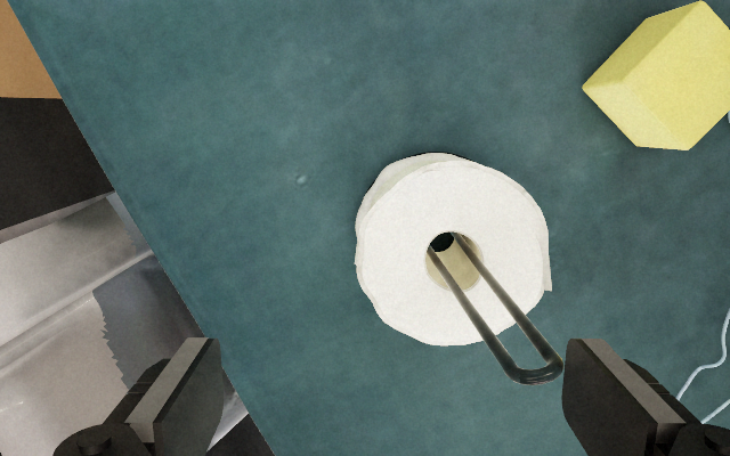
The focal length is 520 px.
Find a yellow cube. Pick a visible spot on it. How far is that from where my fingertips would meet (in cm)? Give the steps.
Where the fingertips would meet: at (391, 361), depth ≈ 13.6 cm
Yellow cube: at (662, 88), depth ≈ 35.7 cm
Ahead = object depth - fingertip depth = 35.7 - 13.6 = 22.1 cm
Right of the fingertips ≈ 19.6 cm
Down from the fingertips ≈ -13.0 cm
Straight-line distance = √(ahead² + right² + down²) = √(22.1² + 19.6² + (-13.0)²) = 32.3 cm
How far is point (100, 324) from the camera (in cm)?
60.1
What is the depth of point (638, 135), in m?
0.411
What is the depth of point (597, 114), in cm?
43.1
